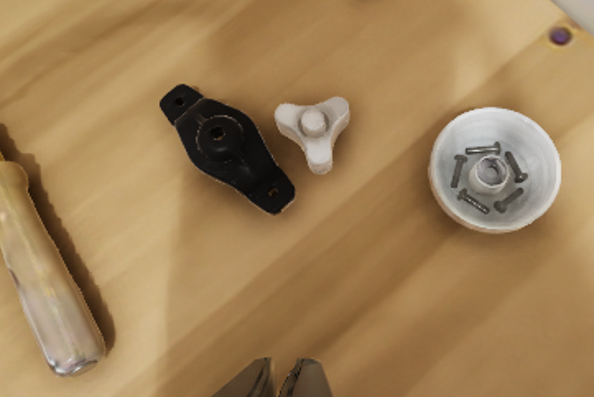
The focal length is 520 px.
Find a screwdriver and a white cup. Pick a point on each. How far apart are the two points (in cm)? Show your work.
Screwdriver: pixel (51, 295), depth ≈ 14.8 cm
White cup: pixel (543, 158), depth ≈ 16.2 cm
Difference in the image plane ≈ 15.2 cm
Depth difference = 16.2 − 14.8 = 1.4 cm
Straight-line distance = √(difference in the image plane² + depth difference²) = √(15.2² + 1.4²) = 15.3 cm
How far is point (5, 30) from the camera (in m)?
0.189
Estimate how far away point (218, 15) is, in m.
0.188
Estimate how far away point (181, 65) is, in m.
0.183
